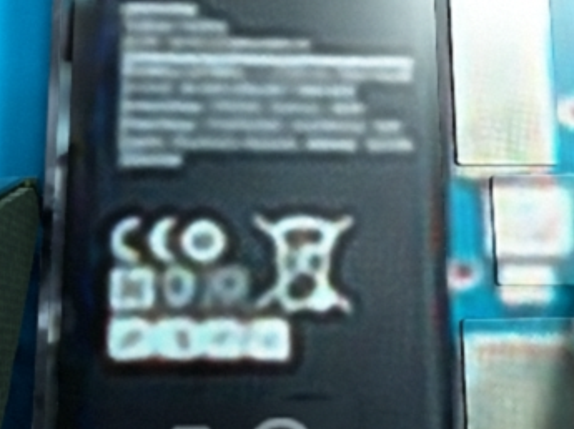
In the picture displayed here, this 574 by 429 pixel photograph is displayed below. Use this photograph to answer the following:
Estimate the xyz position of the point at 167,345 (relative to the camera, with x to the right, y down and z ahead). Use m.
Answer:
(-0.015, 0.016, 0.101)

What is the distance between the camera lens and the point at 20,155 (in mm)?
136

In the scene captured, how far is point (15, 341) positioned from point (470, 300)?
56 mm

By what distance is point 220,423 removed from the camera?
0.10m

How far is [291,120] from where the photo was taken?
0.349ft

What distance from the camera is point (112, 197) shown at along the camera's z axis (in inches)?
4.08

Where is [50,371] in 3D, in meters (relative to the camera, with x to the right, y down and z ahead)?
(-0.029, 0.019, 0.102)

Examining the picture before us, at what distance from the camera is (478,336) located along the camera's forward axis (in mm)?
104

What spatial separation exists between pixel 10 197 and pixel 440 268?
0.05 metres

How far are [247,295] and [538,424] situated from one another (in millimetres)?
39

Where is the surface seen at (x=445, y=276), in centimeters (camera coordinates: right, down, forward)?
(2.0, 0.8, 10.4)

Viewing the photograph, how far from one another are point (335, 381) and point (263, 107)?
0.04 meters

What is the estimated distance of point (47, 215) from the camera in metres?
0.11

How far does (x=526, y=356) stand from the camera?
0.341ft

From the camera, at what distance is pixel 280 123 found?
10.6 centimetres

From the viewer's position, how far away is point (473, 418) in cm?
10.2
